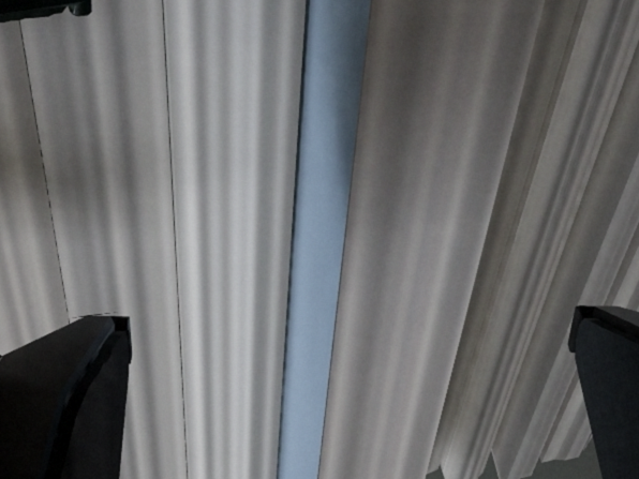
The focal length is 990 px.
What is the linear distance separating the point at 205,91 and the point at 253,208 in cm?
2.5

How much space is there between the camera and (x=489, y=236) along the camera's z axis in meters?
0.192

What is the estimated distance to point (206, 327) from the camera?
0.186m

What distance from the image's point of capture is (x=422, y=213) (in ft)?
0.360

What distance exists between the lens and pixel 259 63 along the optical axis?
0.483 ft

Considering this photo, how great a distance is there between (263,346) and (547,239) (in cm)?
5.8

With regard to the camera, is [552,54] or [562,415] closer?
[552,54]

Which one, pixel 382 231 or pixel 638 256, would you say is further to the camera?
pixel 638 256

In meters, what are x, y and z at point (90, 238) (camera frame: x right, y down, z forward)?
(-0.039, 0.000, 0.167)

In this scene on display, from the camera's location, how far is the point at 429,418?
0.137 metres

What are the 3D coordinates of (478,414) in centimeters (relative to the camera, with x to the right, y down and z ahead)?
(3.7, 4.1, 23.0)

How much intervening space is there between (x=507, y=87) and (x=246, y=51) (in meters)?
0.056

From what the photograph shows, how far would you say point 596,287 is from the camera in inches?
8.02

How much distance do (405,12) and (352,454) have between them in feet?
0.233

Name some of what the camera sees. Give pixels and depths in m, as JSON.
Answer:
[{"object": "stacked book", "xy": [249, 117], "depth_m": 0.154}]

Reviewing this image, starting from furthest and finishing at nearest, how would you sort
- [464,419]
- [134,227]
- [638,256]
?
[464,419] → [638,256] → [134,227]

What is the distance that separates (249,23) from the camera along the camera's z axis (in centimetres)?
14.2

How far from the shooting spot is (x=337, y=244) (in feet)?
0.386
